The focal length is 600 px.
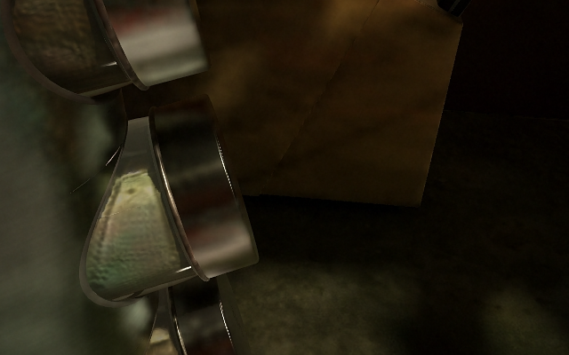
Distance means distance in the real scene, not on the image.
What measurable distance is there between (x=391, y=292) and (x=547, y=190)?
132 mm

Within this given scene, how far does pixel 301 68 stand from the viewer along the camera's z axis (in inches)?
10.82

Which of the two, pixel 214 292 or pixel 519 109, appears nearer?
pixel 214 292

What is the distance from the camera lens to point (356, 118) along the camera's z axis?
0.958 ft

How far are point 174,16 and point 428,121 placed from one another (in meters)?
0.21

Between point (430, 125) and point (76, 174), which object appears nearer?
point (76, 174)

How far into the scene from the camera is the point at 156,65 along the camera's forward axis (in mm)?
104

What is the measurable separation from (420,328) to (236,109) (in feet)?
0.44

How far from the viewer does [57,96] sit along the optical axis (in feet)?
0.33

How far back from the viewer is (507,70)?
39.5 centimetres

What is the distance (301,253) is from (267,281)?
0.03 meters

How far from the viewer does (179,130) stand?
130 millimetres

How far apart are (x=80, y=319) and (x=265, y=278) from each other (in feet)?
0.55

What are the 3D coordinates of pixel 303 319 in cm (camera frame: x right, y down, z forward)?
(0.9, 6.5, 27.4)

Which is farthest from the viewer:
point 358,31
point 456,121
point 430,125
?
point 456,121

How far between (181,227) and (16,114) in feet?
0.14

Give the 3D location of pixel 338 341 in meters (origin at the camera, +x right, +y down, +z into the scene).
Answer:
(0.024, 0.073, 0.266)

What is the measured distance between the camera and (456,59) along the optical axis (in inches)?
15.47

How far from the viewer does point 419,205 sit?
324 mm

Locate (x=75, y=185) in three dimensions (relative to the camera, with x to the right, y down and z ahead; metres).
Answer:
(-0.040, 0.002, 0.113)

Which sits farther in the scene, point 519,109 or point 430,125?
point 519,109

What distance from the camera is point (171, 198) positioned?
0.12 metres

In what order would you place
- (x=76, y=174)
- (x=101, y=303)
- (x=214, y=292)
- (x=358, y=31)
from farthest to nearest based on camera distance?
(x=358, y=31)
(x=214, y=292)
(x=101, y=303)
(x=76, y=174)
